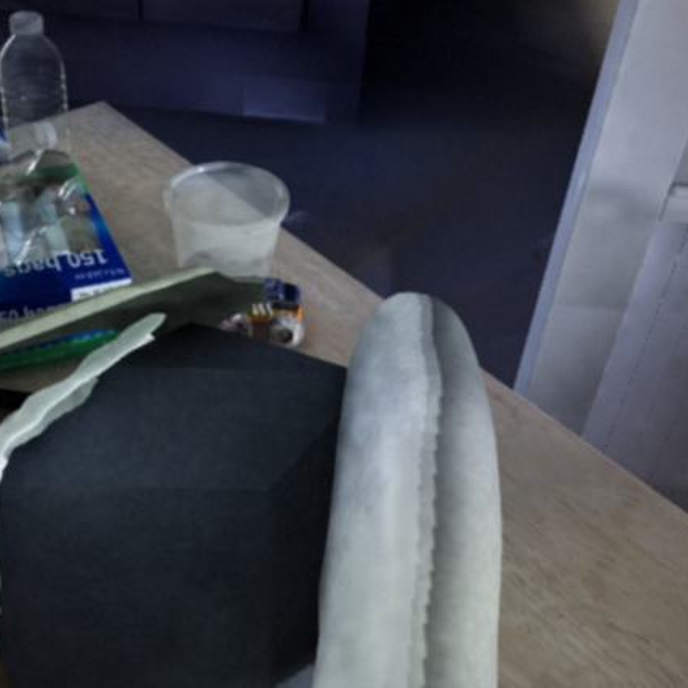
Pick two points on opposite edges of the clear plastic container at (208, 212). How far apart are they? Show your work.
True size ~ 10.4 cm
Opposite edges: (165, 208), (279, 226)
Apparent size = sqrt((279 - 165)**2 + (226 - 208)**2) = 115 px
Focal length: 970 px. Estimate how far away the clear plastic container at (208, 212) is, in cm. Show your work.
Distance from the camera = focal length * true size / apparent size = 970 * 10.4 / 115 = 87.7 cm
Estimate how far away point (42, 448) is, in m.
0.474
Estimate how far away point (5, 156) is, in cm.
100.8
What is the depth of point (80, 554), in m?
0.491
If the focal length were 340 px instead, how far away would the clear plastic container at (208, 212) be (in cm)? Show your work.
Distance from the camera = focal length * true size / apparent size = 340 * 10.4 / 115 = 30.7 cm
